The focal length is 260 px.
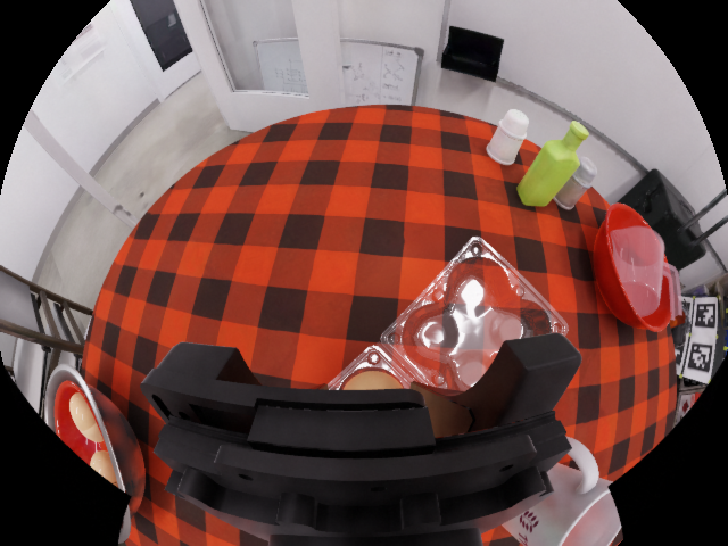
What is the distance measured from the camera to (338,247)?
0.24 meters

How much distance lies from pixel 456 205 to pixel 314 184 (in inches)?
6.22

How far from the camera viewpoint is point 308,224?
0.826ft

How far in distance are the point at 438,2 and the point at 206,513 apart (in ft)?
4.39

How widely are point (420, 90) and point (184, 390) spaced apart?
1.26m

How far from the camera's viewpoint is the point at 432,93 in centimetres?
91.8

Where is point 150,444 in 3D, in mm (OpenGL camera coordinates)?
(-231, -186, -164)

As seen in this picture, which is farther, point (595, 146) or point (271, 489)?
point (595, 146)

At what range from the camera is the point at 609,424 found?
0.16 metres

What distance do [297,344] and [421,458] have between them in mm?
195

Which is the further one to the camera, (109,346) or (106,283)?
(106,283)

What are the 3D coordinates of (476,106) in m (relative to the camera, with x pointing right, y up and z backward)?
(0.487, 0.724, -0.877)

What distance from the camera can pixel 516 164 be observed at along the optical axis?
285mm

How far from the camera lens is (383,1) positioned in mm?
581

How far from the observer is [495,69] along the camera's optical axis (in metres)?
0.60

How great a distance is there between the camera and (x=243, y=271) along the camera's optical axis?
235mm

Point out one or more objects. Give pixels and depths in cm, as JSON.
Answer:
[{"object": "white shaker", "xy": [506, 152], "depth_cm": 26.5}, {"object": "steel bowl", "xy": [124, 430], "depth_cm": 13.7}, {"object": "clear plastic jug", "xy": [631, 254], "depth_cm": 17.3}, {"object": "green bottle", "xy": [557, 171], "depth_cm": 19.6}]

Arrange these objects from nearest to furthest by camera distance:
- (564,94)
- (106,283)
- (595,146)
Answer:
1. (106,283)
2. (564,94)
3. (595,146)
